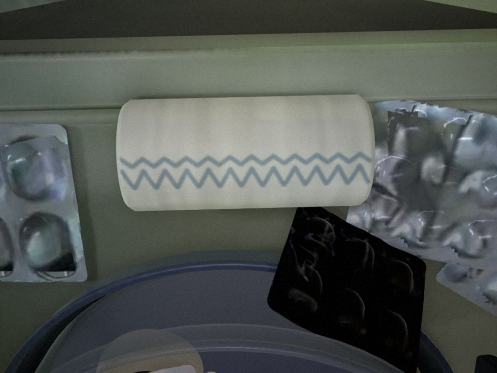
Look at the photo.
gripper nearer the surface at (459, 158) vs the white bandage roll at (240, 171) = The white bandage roll at (240, 171)
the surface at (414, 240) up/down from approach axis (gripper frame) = 13 mm down
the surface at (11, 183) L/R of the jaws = Left
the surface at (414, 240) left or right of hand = Right
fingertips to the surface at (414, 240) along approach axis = 90 mm
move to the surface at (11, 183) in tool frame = 88 mm left / 12 mm up / 90 mm forward
